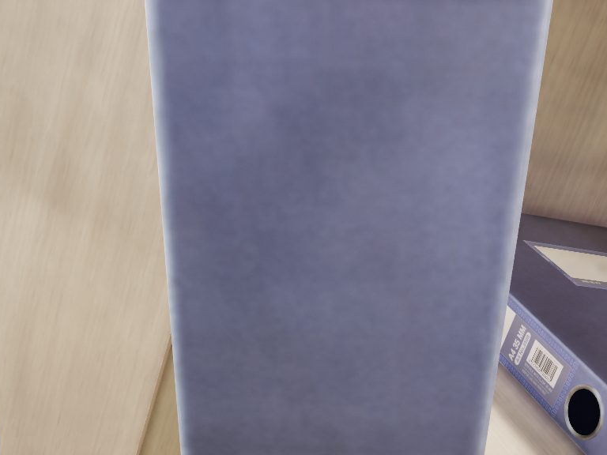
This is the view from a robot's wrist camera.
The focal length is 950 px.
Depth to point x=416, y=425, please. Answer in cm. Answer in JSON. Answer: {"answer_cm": 10.3}
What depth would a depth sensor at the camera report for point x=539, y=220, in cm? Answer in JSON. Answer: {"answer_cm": 71.1}
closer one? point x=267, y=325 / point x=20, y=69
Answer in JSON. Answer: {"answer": "point x=267, y=325"}
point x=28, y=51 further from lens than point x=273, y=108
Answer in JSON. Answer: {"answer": true}
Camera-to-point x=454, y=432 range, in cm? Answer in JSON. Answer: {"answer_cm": 10.3}
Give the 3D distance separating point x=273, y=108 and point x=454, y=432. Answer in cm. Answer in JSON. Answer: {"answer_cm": 4.3}
